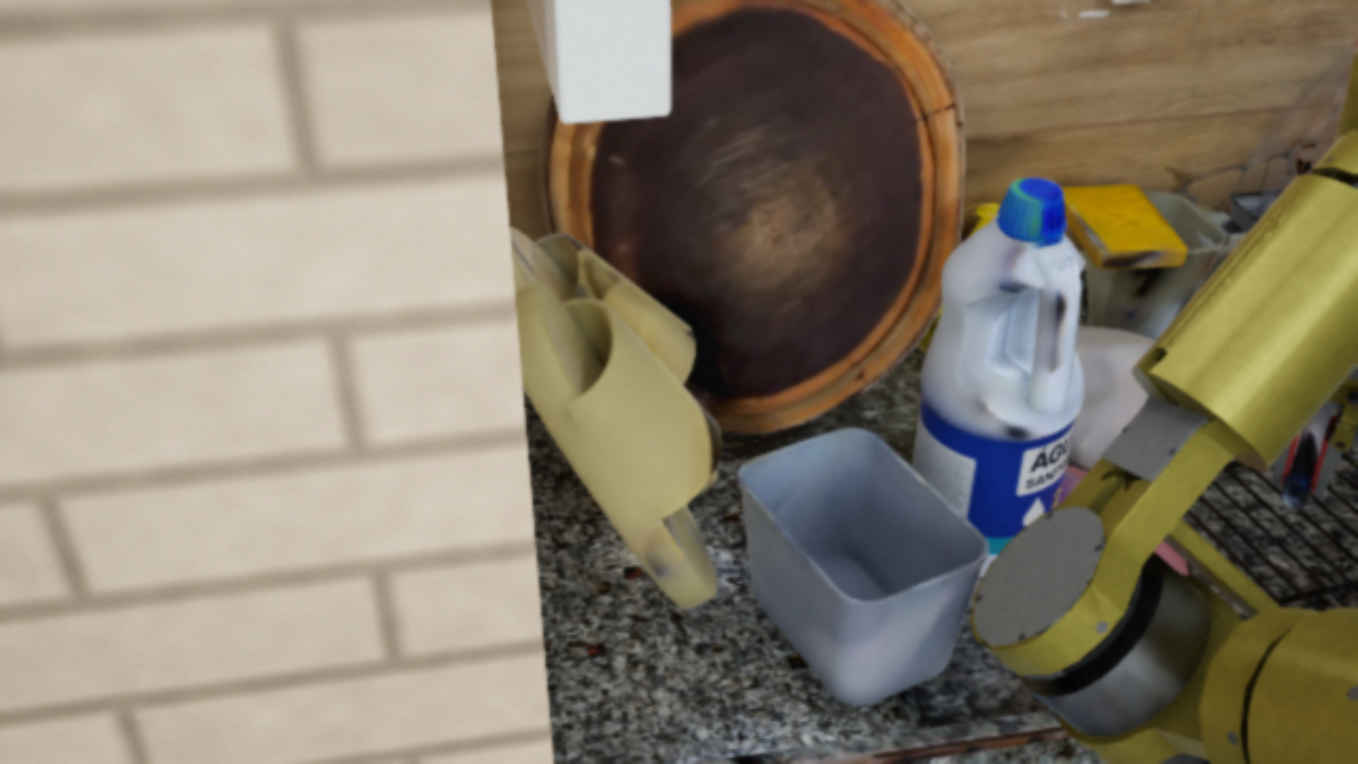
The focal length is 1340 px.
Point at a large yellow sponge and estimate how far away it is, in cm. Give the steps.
Location: (1121, 223)
Edges: (1071, 229), (1169, 224)
Apparent size = sqrt((1169 - 1071)^2 + (229 - 224)^2) = 98 px
Physical size: about 8.2 cm
Depth = focal length * physical size / apparent size = 1340 * 8.2 / 98 = 112.1 cm
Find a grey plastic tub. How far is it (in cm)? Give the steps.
Location: (832, 516)
Edges: (775, 450), (946, 663)
Apparent size = sqrt((946 - 775)^2 + (663 - 450)^2) = 273 px
Physical size: about 18.3 cm
Depth = focal length * physical size / apparent size = 1340 * 18.3 / 273 = 89.8 cm
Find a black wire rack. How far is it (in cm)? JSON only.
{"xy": [1308, 595], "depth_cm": 94.8}
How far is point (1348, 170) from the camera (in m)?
0.53
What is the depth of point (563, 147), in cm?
100.4
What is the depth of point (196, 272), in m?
0.47
